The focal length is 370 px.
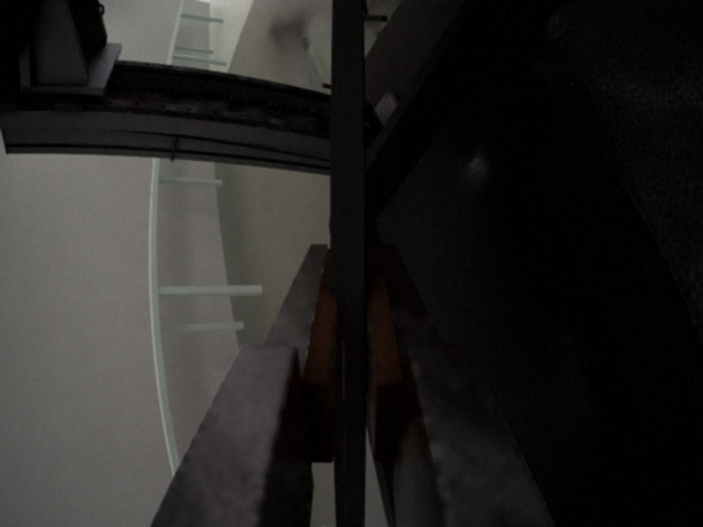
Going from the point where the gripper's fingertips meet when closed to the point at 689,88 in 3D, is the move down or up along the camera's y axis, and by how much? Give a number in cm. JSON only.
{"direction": "up", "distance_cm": 8.0}

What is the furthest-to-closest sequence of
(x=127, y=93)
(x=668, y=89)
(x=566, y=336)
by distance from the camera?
(x=127, y=93) > (x=566, y=336) > (x=668, y=89)

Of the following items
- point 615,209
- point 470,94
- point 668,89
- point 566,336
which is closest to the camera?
point 668,89

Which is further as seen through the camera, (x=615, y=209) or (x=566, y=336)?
(x=566, y=336)

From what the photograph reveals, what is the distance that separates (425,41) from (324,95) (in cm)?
23.4

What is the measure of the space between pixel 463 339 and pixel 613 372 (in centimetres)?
10.7

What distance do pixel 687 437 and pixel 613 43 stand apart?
0.199 metres

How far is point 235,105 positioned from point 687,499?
70.8 centimetres

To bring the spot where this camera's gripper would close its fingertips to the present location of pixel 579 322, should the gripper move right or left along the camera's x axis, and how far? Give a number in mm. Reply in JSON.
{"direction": "right", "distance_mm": 122}

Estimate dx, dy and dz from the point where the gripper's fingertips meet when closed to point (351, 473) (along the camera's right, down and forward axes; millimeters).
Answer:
(0, 36, -23)

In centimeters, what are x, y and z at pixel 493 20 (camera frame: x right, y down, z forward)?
(9.5, -16.2, 19.3)

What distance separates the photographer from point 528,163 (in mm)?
194

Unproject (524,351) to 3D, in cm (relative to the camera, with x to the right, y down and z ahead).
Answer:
(10.3, 5.3, 19.7)

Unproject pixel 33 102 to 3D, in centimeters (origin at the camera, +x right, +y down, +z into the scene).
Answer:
(-42.6, -21.6, 32.3)

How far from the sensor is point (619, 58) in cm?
12.7

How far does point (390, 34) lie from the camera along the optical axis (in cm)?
72.1

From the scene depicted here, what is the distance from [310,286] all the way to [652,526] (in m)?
0.180

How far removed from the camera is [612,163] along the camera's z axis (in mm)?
136

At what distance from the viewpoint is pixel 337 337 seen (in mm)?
60

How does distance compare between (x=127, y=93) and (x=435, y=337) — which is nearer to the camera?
(x=435, y=337)

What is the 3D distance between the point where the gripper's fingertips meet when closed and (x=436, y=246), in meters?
0.188

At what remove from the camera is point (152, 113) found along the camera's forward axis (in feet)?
1.437

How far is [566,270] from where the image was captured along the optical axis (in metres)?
0.176

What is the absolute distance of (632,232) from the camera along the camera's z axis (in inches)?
5.60

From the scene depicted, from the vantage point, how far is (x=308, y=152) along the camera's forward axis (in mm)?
648

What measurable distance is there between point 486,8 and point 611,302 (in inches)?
7.54

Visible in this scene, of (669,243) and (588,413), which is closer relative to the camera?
(669,243)
